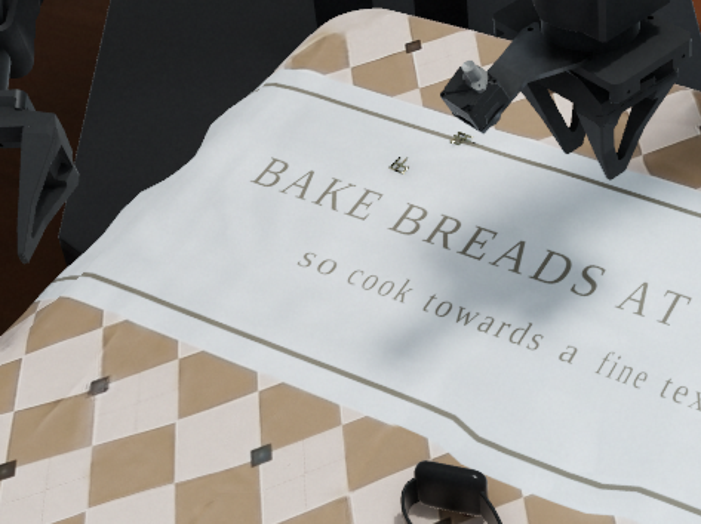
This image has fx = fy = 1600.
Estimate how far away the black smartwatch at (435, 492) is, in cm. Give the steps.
Actual span: about 4.8 cm
Edge pixels: (402, 492), (488, 492)
Span in the image = 488 - 402 = 86 px
Depth = focal length * actual span / span in the image = 1600 * 4.8 / 86 = 89.3 cm
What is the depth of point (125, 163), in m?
1.483
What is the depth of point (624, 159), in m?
0.963
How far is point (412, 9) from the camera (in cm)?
164.7
